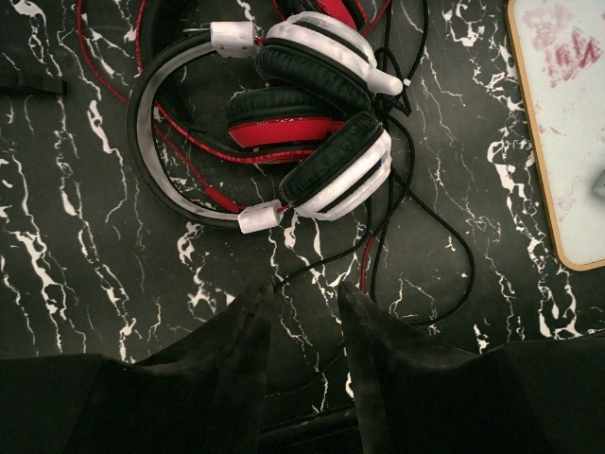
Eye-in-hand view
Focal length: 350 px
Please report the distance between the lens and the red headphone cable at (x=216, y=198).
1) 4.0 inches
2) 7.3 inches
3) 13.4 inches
3)
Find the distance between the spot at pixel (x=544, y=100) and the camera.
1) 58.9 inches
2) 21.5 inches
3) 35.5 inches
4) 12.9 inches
4)
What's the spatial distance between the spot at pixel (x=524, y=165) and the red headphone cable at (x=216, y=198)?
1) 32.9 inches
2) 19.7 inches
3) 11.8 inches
3)
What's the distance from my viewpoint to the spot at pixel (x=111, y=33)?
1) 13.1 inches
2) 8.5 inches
1)
